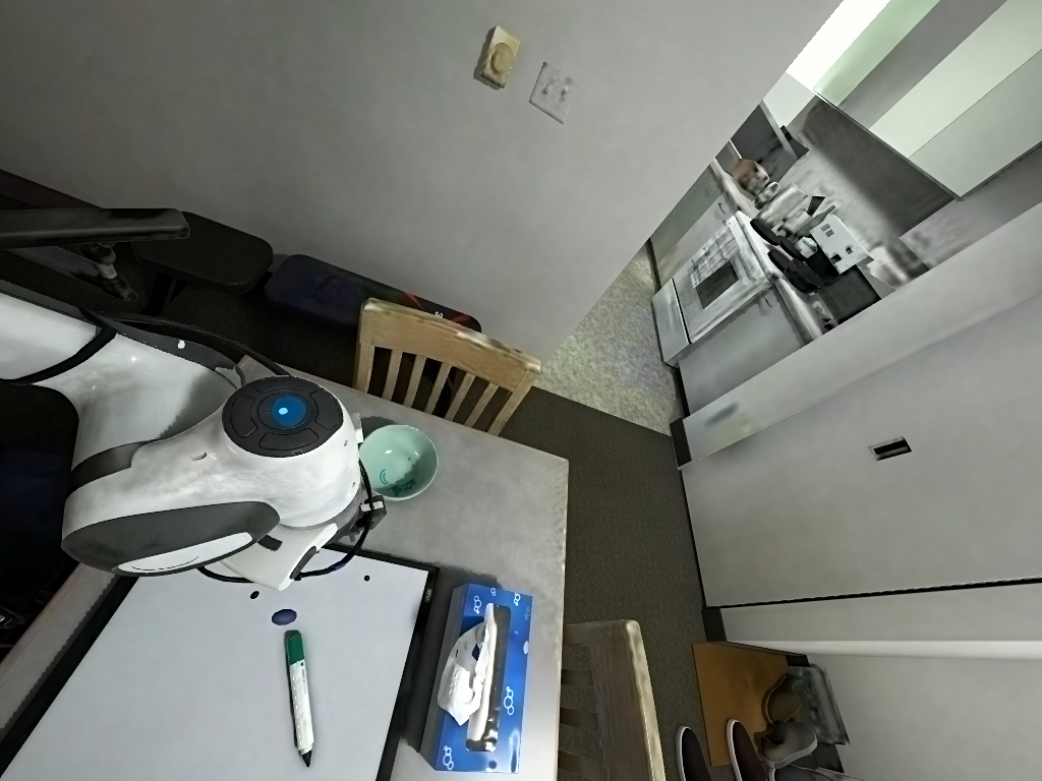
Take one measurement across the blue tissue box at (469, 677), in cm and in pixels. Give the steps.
Actual size ≈ 14.6 cm
Edges: (435, 675), (524, 682)
Apparent size = √((524 − 435)² + (682 − 675)²) = 89 px
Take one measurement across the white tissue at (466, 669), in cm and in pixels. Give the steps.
Actual size ≈ 6.1 cm
Edges: (446, 662), (485, 676)
Apparent size = √((485 − 446)² + (676 − 662)²) = 41 px
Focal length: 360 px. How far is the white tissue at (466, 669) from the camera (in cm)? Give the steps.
Depth = focal length × actual size ÷ apparent size = 360 × 6.1 ÷ 41 = 53.6 cm
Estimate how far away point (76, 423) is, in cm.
115.1
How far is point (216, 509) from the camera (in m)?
0.243
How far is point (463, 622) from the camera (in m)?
0.571
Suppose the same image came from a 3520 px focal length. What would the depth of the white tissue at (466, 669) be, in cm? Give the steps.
Depth = focal length × actual size ÷ apparent size = 3520 × 6.1 ÷ 41 = 523.7 cm
